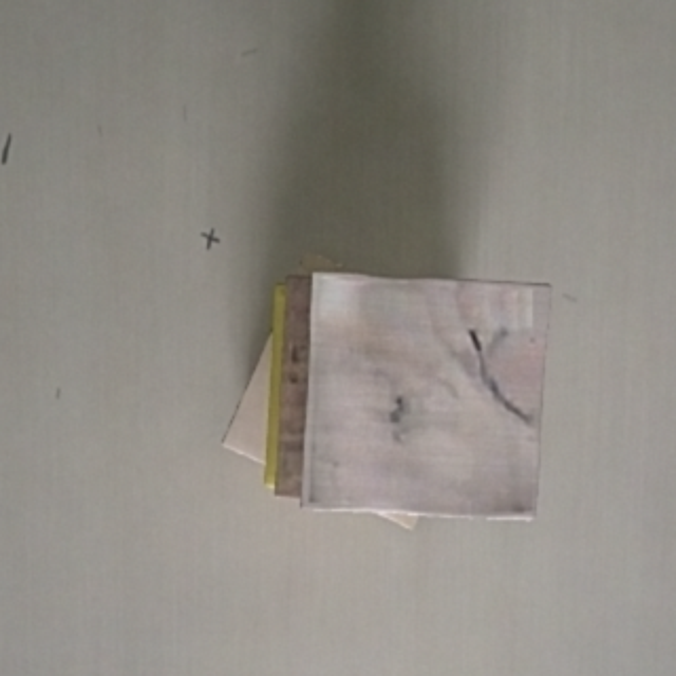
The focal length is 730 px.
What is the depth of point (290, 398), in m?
0.162
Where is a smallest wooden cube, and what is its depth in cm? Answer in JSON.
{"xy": [451, 379], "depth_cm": 12.2}
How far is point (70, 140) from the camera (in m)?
0.350
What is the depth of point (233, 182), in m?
0.352
